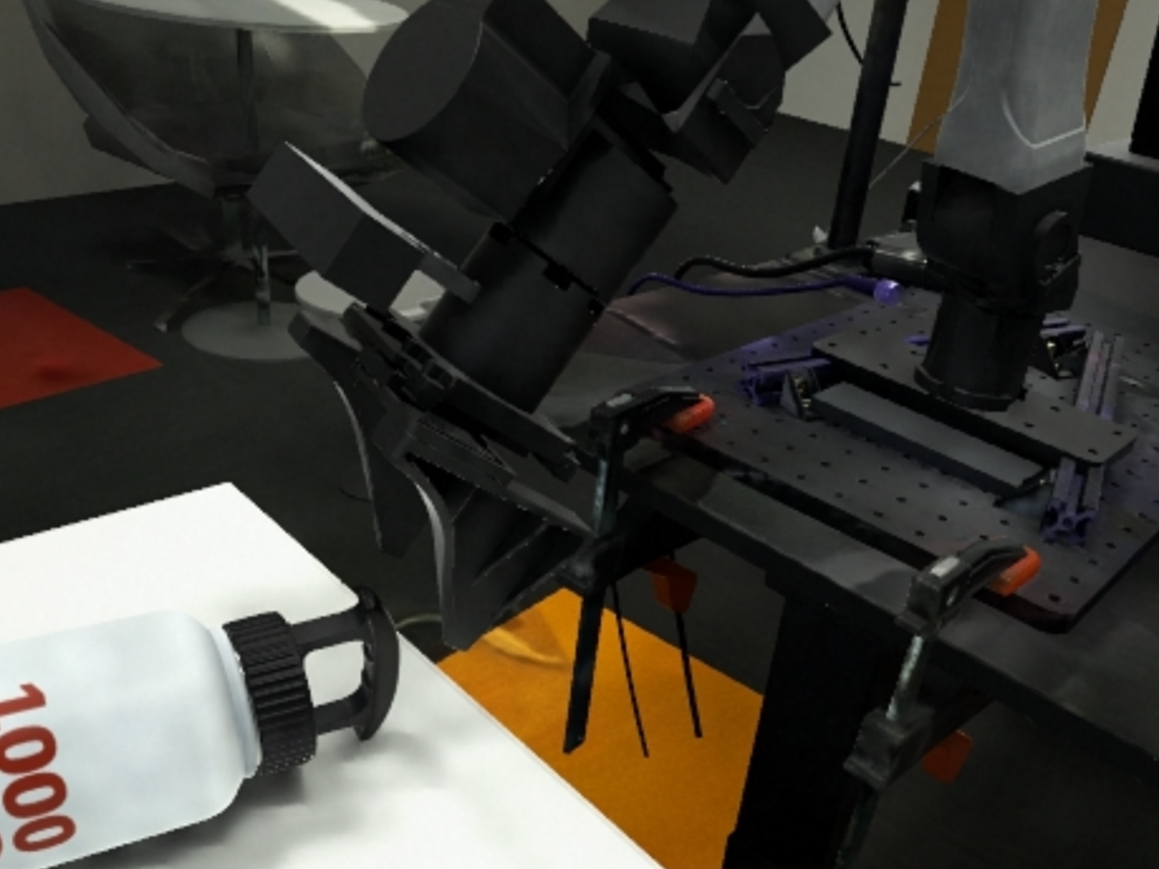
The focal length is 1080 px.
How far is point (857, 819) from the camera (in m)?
0.558
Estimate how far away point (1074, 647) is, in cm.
52.0
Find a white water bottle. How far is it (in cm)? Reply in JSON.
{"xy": [89, 701], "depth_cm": 40.5}
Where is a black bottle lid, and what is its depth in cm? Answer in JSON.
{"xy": [261, 647], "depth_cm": 45.2}
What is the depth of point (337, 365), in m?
0.457
